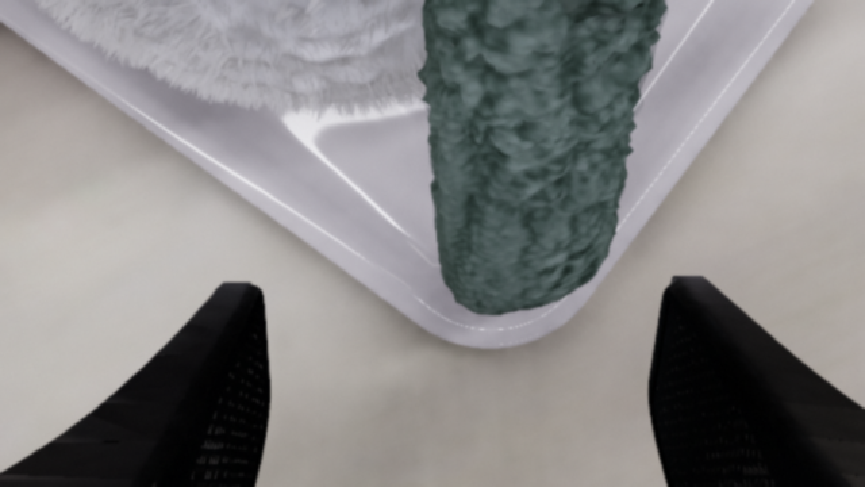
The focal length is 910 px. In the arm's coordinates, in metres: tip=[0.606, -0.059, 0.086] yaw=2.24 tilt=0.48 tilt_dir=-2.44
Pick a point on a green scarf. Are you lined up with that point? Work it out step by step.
Green scarf: pixel (521, 65)
Where the gripper would land: (458, 301)
Offset right in the image ≈ 0.008 m
Offset up in the image ≈ 0.039 m
Image right, in the arm's axes = (cos(yaw), sin(yaw)) = (cos(2.24), sin(2.24)) = (-0.620, 0.784)
Image up, in the arm's axes = (-sin(yaw), cos(yaw)) = (-0.784, -0.620)
Move = offset right * image right + offset up * image up = 0.008 * (-0.620, 0.784) + 0.039 * (-0.784, -0.620) = (-0.036, -0.018) m
Goal = tip + move = (0.606, -0.059) + (-0.036, -0.018) = (0.570, -0.077) m
Length of the move = sqrt((-0.036)^2 + (-0.018)^2) = 0.040 m
Lined up (within 0.02 m)? 0.040 >= 0.02, so no
